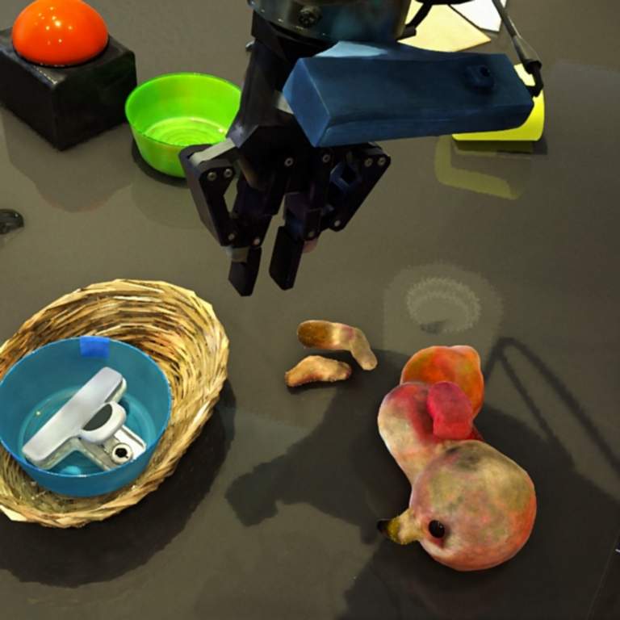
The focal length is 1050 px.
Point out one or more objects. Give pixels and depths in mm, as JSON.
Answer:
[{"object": "white clip", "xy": [102, 421], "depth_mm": 708}, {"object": "orange pink plush toy", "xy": [463, 490], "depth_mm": 686}]

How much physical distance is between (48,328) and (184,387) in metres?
0.112

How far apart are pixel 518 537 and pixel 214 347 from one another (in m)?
0.258

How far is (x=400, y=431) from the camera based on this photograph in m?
0.734

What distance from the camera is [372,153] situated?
641 mm

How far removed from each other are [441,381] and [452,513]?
0.106 meters

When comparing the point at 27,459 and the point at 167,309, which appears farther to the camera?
the point at 167,309

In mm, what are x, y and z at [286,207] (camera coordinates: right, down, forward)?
(-15, -64, 659)

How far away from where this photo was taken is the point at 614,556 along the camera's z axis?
179.9 centimetres

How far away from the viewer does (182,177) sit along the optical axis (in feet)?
3.246

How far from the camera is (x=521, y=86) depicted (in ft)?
1.826

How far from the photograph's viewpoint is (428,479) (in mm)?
704

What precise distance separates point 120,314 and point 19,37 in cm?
31.6

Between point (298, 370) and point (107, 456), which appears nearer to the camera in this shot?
point (107, 456)

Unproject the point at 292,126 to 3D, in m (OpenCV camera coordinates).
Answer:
(-0.009, -0.100, 0.576)

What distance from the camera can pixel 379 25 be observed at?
542 mm

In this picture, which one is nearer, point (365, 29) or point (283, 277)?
point (365, 29)

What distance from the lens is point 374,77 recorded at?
20.10 inches
